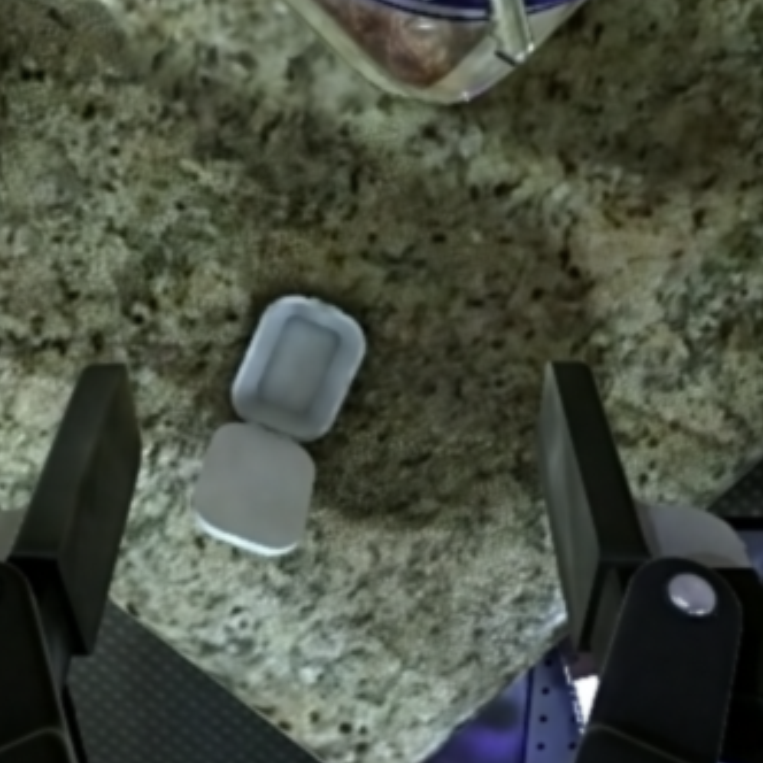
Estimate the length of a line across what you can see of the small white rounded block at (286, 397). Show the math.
Actual size ≈ 10.2 cm
Edges: (236, 546), (319, 301)
Size in the image = √((319 − 236)² + (546 − 301)²) = 259 px
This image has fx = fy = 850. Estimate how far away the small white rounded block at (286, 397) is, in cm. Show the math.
Distance = focal length × actual size / size in the image = 850 × 10.2 / 259 = 33.5 cm
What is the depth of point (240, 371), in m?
0.358
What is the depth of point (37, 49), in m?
0.336
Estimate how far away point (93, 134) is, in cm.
34.4
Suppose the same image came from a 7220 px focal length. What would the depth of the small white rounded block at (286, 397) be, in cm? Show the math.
Distance = focal length × actual size / size in the image = 7220 × 10.2 / 259 = 284.3 cm
